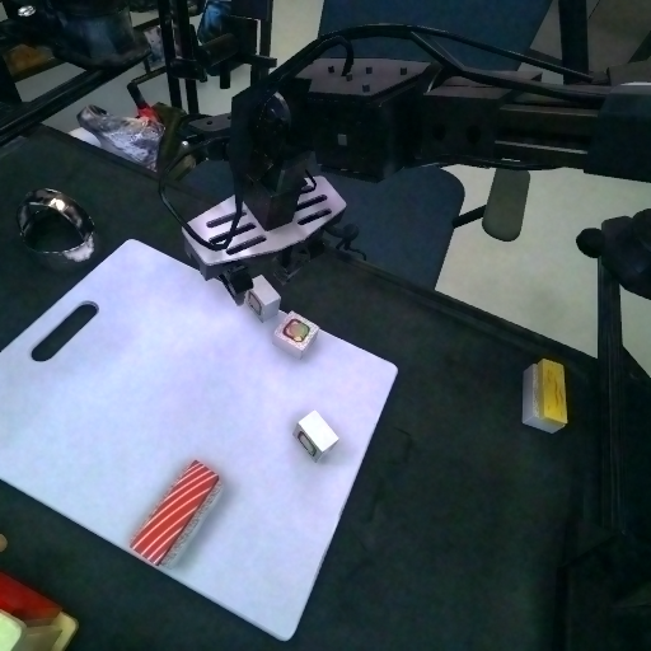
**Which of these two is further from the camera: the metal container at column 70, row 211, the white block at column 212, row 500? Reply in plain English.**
Of the metal container at column 70, row 211 and the white block at column 212, row 500, the camera is farther from the metal container.

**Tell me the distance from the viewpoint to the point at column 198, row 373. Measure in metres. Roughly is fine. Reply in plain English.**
Relative to the camera, the point at column 198, row 373 sits at a depth of 0.43 metres.

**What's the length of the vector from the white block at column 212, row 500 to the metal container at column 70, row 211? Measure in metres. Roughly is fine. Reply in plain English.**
The distance of the white block at column 212, row 500 from the metal container at column 70, row 211 is about 0.33 metres.

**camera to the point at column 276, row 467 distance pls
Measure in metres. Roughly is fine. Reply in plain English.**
The camera sees the point at column 276, row 467 at a depth of 0.39 metres.

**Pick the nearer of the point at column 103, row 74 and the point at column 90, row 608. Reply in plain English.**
In the depth comparison of the point at column 103, row 74 and the point at column 90, row 608, the closer one is the point at column 90, row 608.

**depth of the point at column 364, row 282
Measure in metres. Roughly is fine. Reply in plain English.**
The z-distance from the camera to the point at column 364, row 282 is 0.55 metres.

